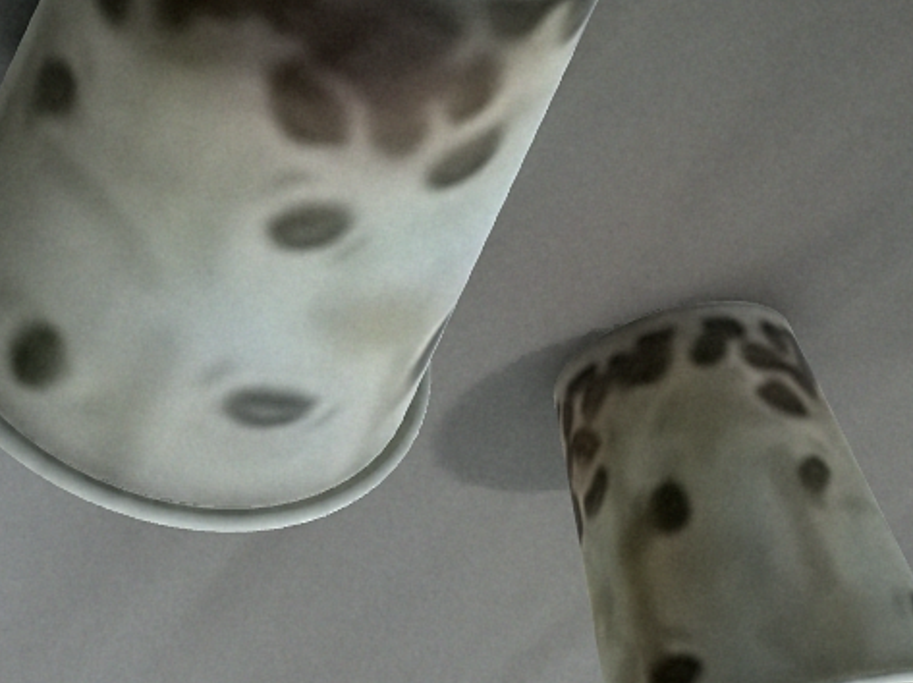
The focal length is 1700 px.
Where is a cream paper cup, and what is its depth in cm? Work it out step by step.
Position in the image: (769, 545)
Endpoints: (581, 556), (877, 504)
Size in the image = √((877 − 581)² + (556 − 504)²) = 301 px
Real size ≈ 6.2 cm
Depth = focal length × real size / size in the image = 1700 × 6.2 / 301 = 35.0 cm
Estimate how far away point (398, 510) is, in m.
0.42
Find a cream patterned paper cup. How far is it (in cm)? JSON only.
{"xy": [317, 81], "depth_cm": 18.3}
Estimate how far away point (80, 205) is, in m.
0.20
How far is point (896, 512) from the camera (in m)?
0.51
